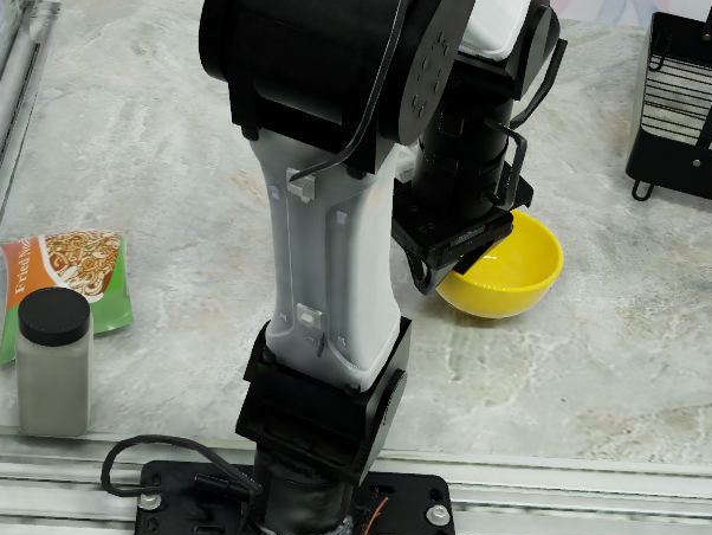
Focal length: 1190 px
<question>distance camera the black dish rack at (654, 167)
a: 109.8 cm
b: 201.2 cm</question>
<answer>a: 109.8 cm</answer>
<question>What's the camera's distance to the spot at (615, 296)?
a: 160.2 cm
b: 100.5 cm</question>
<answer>b: 100.5 cm</answer>
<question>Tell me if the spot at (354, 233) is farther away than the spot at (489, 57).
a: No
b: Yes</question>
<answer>a: No</answer>
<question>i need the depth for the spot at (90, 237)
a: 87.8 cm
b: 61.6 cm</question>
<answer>a: 87.8 cm</answer>
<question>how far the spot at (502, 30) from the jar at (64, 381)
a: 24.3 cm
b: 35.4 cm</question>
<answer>b: 35.4 cm</answer>
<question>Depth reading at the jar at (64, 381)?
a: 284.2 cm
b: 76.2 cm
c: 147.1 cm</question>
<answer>b: 76.2 cm</answer>
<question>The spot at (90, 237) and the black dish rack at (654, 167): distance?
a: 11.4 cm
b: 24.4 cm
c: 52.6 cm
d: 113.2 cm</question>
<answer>c: 52.6 cm</answer>
